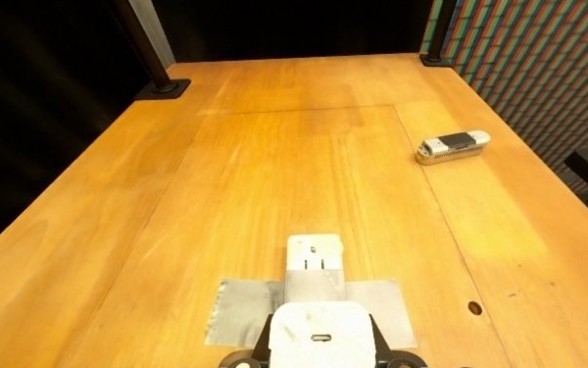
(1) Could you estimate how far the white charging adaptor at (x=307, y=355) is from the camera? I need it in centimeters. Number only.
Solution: 8.6
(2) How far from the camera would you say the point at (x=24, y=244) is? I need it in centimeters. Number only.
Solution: 25.1
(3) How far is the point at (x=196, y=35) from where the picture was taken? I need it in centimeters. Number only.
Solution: 52.8
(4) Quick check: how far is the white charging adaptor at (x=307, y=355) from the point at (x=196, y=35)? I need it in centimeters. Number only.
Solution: 62.4
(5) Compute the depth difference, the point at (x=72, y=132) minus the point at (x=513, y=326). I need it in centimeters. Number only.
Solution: 23.2
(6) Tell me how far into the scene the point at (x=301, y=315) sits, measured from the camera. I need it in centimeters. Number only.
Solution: 9.6
